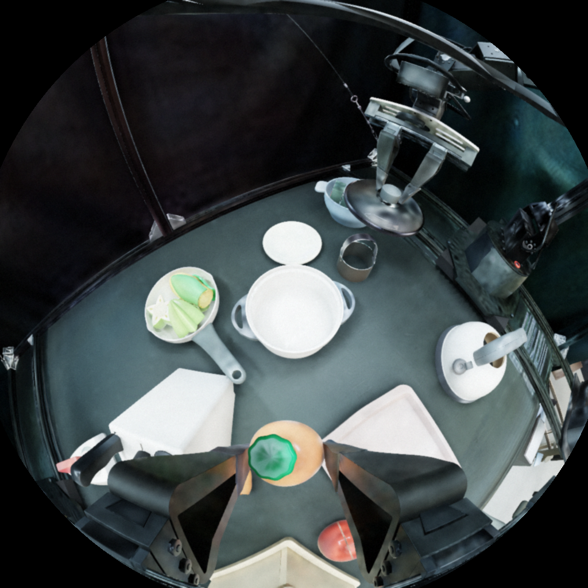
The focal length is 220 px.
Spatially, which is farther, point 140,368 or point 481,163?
point 481,163

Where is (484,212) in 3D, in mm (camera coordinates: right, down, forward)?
(508, -216, 401)

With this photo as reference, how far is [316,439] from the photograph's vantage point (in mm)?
90

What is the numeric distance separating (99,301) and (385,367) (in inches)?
20.10

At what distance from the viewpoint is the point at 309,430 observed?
0.309ft

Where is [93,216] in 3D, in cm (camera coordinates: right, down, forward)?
(-34.1, -13.2, 24.8)

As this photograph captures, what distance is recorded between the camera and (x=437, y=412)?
0.234m

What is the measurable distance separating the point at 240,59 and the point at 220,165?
7.99 inches

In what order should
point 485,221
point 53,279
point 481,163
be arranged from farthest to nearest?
1. point 485,221
2. point 481,163
3. point 53,279

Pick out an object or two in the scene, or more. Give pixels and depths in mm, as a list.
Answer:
- pot lid (405, 219): 233 mm
- red ball like fruit (328, 537): 128 mm
- white round plate (282, 238): 377 mm
- white toy kettle (457, 347): 238 mm

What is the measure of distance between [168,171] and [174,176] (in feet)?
0.049

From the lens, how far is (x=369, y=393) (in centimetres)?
25.4

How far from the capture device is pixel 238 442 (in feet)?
0.722

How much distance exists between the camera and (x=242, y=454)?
0.077 m

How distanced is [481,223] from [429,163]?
381 millimetres

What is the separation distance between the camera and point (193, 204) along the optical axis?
0.376m

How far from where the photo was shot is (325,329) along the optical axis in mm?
294

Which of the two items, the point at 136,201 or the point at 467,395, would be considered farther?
the point at 136,201
